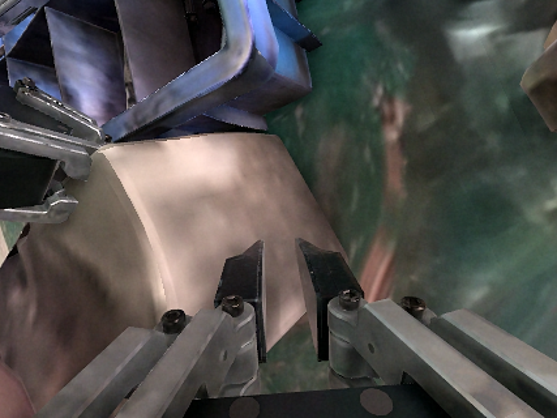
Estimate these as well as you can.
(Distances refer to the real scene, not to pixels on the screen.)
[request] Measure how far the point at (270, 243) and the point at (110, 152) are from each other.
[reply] Best guess: 90 millimeters.
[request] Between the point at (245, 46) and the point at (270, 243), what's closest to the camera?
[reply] Going with the point at (245, 46).
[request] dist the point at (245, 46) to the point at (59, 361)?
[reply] Best guess: 160 millimeters.
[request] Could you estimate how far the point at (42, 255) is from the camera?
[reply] That's 146 millimeters.
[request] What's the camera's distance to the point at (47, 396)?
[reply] The point at (47, 396) sits about 126 millimeters away.
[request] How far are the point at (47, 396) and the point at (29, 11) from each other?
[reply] Straight line: 168 millimeters.
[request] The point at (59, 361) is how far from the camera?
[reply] It's 126 millimeters away.
